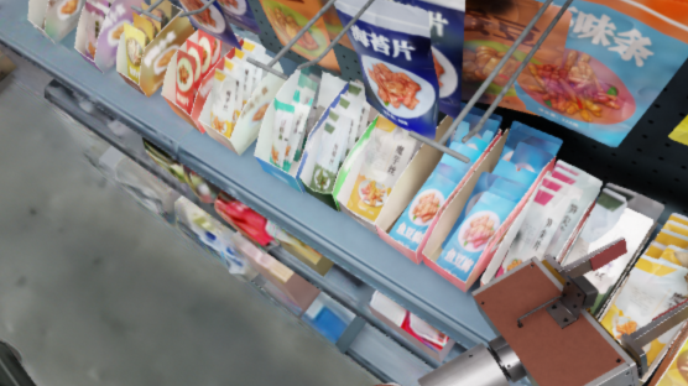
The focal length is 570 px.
| camera range to the spot at pixel column 145, row 172 (m) | 1.75 |
| the spot at pixel column 219, row 251 compared to the spot at pixel column 480, row 67, nearer | spot at pixel column 480, row 67 |
| distance camera to the spot at pixel column 254, row 350 (m) | 1.71 |
| the spot at pixel column 241, row 210 → the spot at pixel column 457, row 369 length (m) | 0.76 |
| sensor-to-spot at pixel column 457, row 369 distance (m) | 0.59 |
